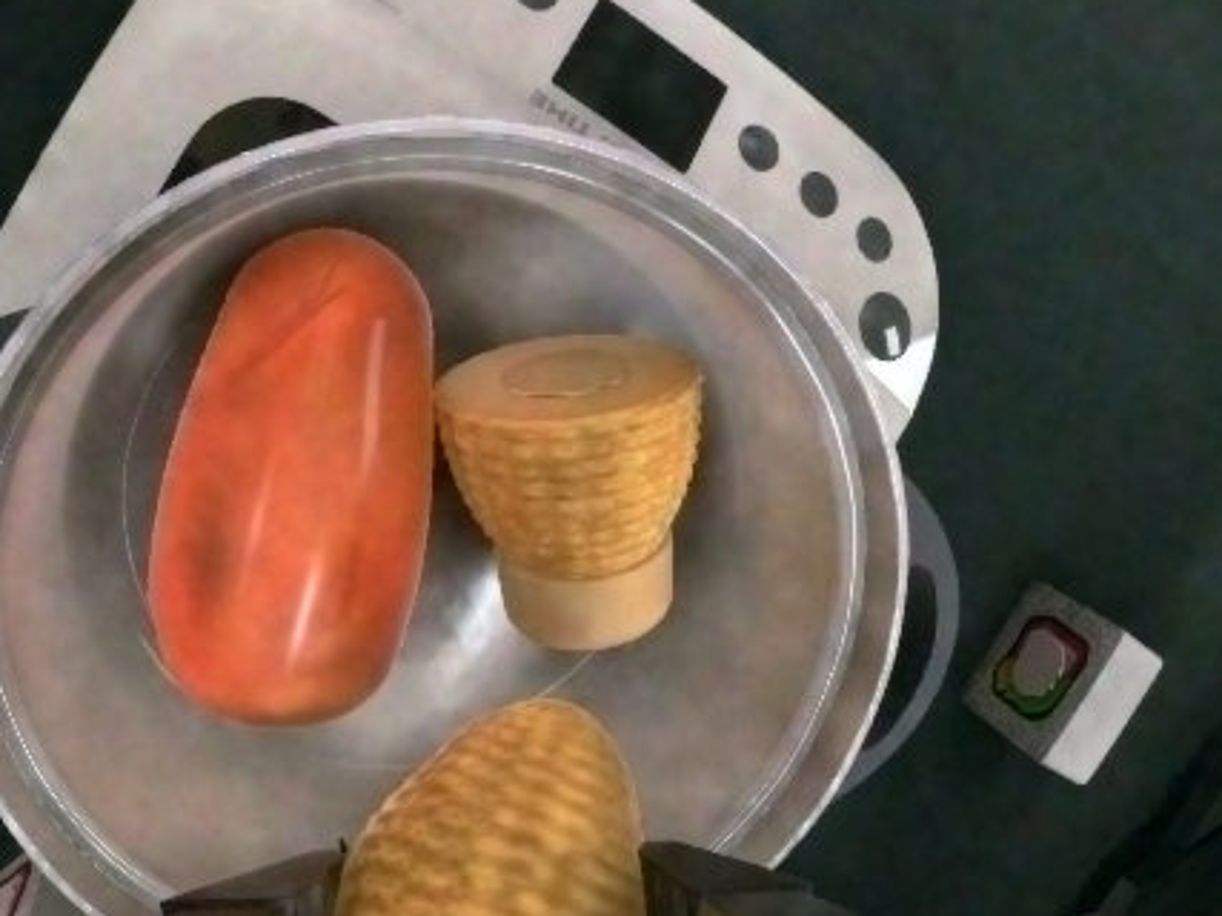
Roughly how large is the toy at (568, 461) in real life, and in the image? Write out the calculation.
True span ~ 4.6 cm
Edges: (568, 335), (568, 649)
Span in pixels = 649 - 335 = 314 px
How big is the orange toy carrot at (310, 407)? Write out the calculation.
True span ~ 6.5 cm
Edges: (257, 729), (340, 229)
Span in pixels = sqrt((340 - 257)**2 + (729 - 229)**2) = 507 px
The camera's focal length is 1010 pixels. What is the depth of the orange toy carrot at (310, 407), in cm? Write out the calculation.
Depth = focal length * true span / span in pixels = 1010 * 6.5 / 507 = 12.9 cm
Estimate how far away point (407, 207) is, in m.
0.150
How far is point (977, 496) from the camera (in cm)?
22.3
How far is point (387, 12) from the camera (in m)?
0.151
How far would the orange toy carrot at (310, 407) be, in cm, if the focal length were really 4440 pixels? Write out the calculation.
Depth = focal length * true span / span in pixels = 4440 * 6.5 / 507 = 56.9 cm
